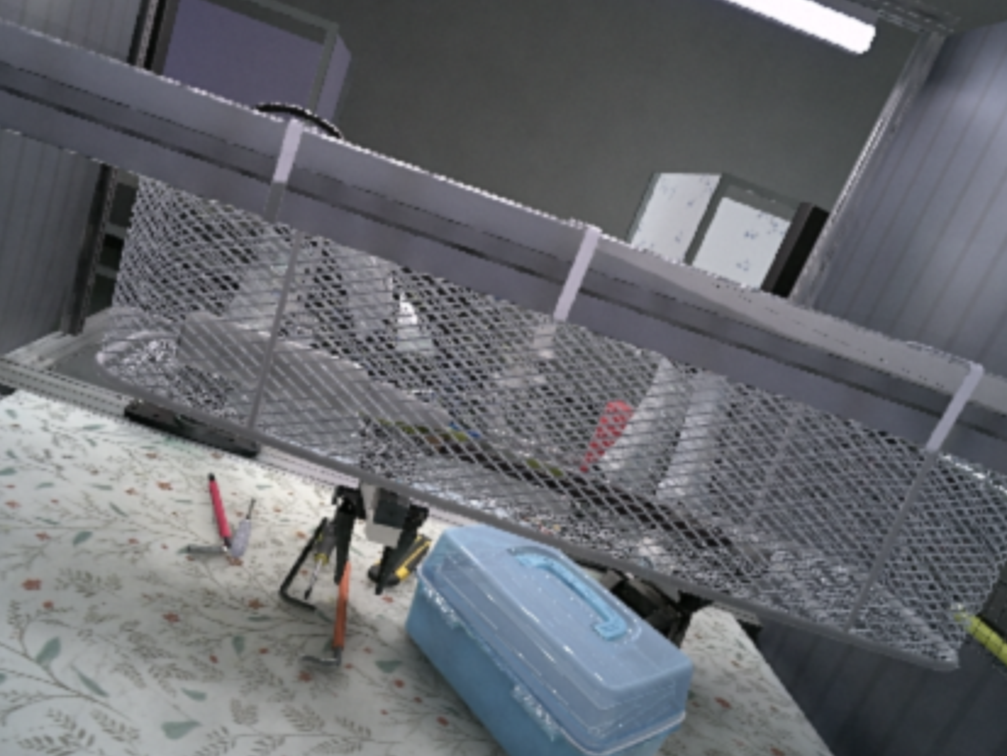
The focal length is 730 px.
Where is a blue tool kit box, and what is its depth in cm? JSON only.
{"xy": [557, 649], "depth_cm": 64.1}
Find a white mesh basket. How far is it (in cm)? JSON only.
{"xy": [281, 169], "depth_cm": 22.5}
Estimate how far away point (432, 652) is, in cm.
76.3
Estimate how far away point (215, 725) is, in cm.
59.7
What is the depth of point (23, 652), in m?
0.60
